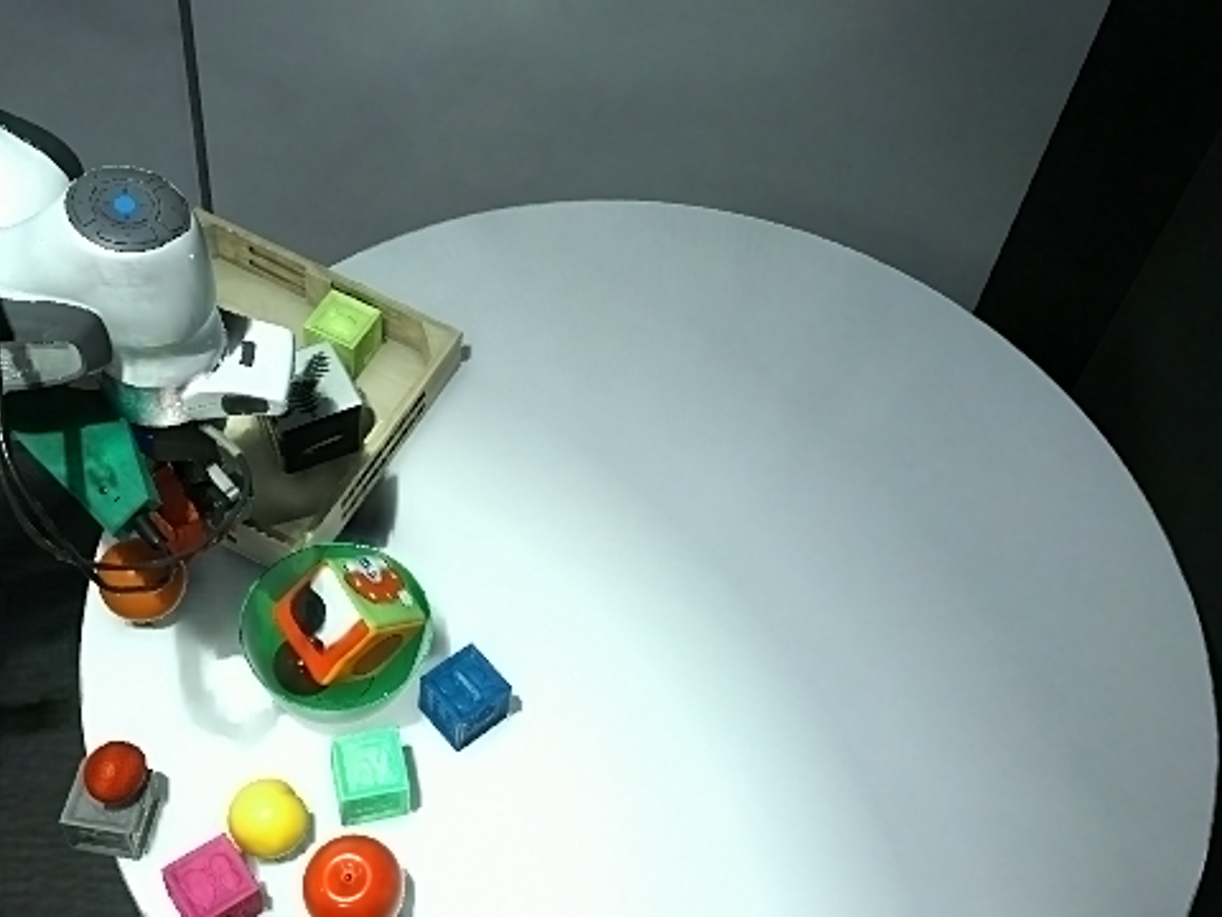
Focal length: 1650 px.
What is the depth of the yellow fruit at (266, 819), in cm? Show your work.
Real size ~ 6.0 cm
Edges: (239, 792), (295, 848)
Size in the image = sqrt((295 - 239)**2 + (848 - 792)**2) = 79 px
Depth = focal length * real size / size in the image = 1650 * 6.0 / 79 = 125.3 cm
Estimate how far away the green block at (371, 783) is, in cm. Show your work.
Real size ~ 7.5 cm
Edges: (361, 731), (378, 820)
Size in the image = sqrt((378 - 361)**2 + (820 - 731)**2) = 91 px
Depth = focal length * real size / size in the image = 1650 * 7.5 / 91 = 136.0 cm
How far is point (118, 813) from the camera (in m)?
1.236
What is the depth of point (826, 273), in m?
1.728
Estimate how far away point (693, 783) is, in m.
1.374
